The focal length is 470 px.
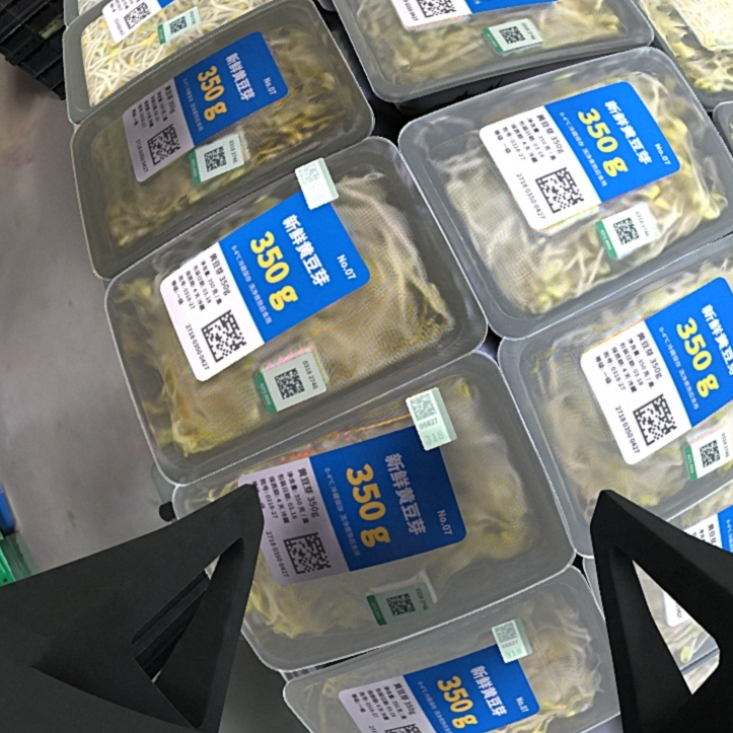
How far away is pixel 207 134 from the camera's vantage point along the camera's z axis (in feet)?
0.733

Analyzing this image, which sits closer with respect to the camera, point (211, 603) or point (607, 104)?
point (211, 603)

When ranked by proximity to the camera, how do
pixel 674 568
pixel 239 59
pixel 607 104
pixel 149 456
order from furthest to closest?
1. pixel 149 456
2. pixel 239 59
3. pixel 607 104
4. pixel 674 568

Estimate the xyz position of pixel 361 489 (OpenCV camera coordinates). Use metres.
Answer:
(-0.003, 0.057, 0.211)

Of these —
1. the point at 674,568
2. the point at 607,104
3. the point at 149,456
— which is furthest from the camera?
the point at 149,456

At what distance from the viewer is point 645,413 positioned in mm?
194

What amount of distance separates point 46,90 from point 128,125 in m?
1.707

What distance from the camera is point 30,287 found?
1224 mm

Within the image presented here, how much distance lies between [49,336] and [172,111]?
1.311 meters

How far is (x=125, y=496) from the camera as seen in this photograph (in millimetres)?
1169

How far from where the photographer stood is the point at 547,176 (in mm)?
201

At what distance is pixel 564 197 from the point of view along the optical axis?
200 millimetres

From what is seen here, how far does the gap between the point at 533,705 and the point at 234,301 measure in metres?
0.270

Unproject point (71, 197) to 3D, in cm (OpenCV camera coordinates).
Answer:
(-94.3, -51.6, 120.4)

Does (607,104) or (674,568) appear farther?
(607,104)

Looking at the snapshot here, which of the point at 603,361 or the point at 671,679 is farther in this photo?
the point at 603,361

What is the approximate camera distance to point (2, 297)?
124.6cm

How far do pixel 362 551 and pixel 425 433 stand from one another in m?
0.065

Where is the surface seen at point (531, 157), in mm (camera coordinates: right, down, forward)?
(80, -102, 202)

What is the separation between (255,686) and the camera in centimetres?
112.3

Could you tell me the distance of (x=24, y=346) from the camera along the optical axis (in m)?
1.227

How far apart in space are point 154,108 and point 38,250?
1383 mm

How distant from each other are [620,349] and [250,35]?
27.0cm
